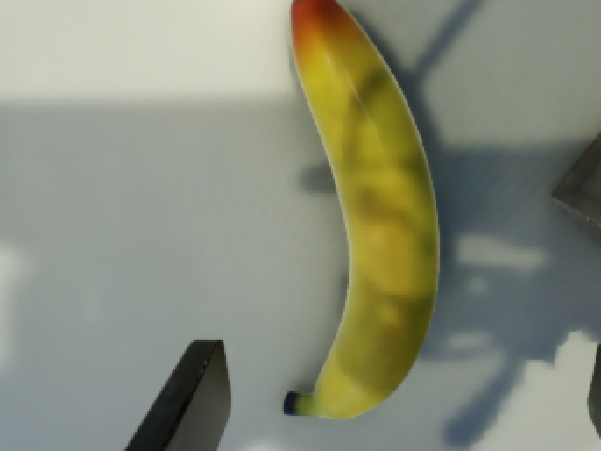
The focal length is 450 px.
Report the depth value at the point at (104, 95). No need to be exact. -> Around 7 inches.
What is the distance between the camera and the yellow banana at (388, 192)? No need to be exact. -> Around 6 inches.
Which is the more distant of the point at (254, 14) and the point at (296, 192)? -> The point at (296, 192).
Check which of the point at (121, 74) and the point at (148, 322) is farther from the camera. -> The point at (148, 322).
